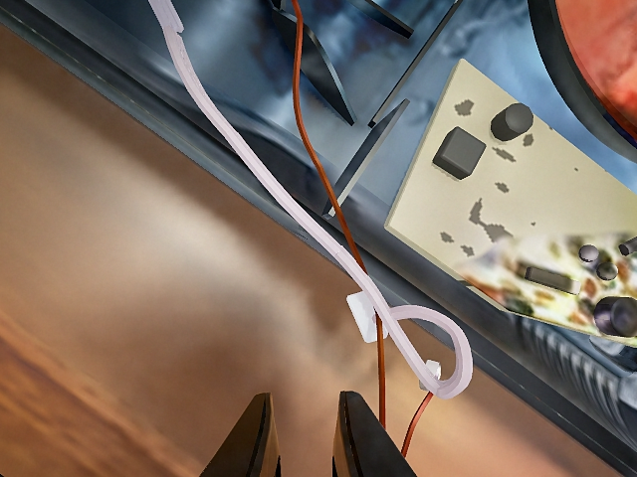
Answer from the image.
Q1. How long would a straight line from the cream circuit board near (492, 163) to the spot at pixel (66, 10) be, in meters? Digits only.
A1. 0.138

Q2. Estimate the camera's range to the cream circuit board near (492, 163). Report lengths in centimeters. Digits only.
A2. 15.6

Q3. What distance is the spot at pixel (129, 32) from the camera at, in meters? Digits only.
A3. 0.137

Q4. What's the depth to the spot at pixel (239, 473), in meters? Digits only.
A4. 0.066

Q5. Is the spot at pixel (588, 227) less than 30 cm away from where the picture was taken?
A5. yes

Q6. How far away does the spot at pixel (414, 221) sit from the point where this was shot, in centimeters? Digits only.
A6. 15.0

